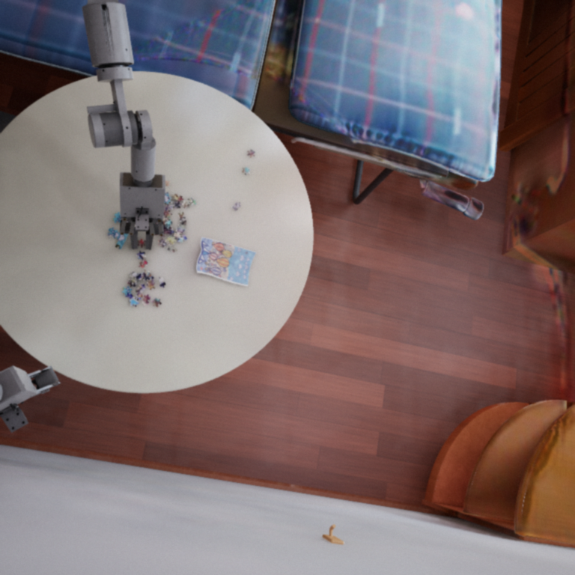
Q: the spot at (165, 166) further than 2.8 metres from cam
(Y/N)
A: N
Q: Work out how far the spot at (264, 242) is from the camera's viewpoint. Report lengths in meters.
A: Approximately 1.42 metres.
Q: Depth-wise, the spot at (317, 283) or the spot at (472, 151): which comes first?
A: The spot at (472, 151) is in front.
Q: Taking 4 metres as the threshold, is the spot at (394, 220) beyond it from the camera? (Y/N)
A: N
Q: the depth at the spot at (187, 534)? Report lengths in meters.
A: Somewhere near 0.80 metres.
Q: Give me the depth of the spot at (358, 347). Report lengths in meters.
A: Estimated at 2.23 metres.
